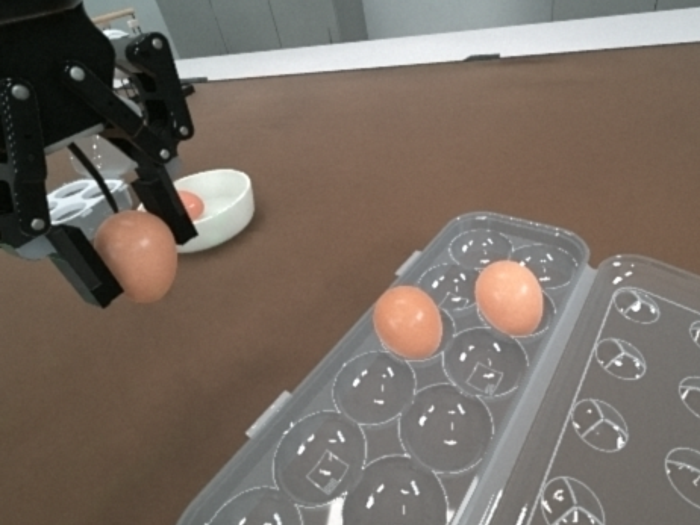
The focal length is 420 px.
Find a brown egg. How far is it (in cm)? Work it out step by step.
Position in the image: (135, 241)
Opposite edges: (117, 213), (165, 294)
Span in the image = sqrt((165 - 117)^2 + (294 - 213)^2) = 94 px
True span ≈ 5.4 cm
Distance from the camera = focal length * true span / span in the image = 420 * 5.4 / 94 = 24.1 cm
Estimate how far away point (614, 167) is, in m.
0.44
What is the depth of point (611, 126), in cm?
51.8
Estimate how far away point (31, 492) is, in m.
0.25
